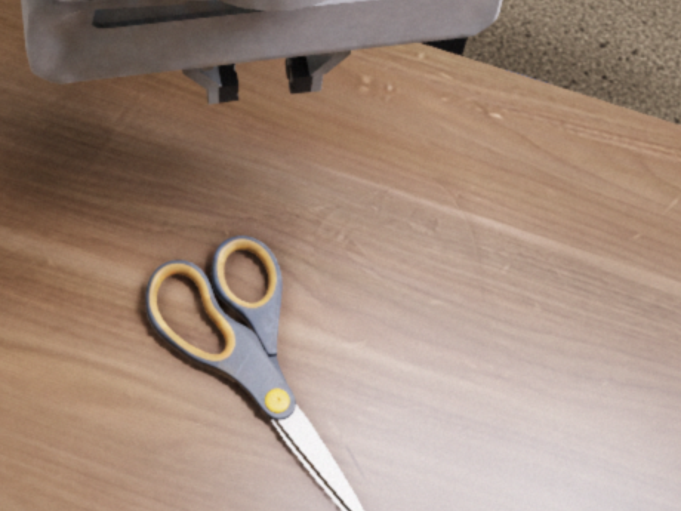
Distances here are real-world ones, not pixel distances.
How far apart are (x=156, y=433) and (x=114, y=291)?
90mm

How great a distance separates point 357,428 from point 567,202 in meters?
0.198

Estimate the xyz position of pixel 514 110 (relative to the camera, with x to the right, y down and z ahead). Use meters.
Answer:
(0.112, -0.093, 0.741)

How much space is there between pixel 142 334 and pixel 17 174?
131 mm

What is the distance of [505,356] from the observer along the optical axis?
2.214ft

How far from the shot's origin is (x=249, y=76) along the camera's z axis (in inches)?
29.01

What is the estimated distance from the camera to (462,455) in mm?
650

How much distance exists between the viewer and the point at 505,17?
1801 millimetres

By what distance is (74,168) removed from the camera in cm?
70.3

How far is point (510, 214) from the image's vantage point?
0.711 m

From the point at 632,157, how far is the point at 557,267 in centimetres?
9.4

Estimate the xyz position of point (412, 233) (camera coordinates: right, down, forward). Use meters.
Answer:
(0.044, -0.013, 0.702)

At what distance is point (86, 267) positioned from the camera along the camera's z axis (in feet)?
2.225

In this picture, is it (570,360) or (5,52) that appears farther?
(5,52)

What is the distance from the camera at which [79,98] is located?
0.722 meters

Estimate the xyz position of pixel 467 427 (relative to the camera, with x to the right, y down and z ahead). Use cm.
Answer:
(7.3, 9.9, 65.6)

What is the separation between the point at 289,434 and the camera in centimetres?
64.0

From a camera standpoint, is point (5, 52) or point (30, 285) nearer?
point (30, 285)

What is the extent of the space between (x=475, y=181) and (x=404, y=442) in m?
0.174

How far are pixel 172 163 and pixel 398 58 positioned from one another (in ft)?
0.538
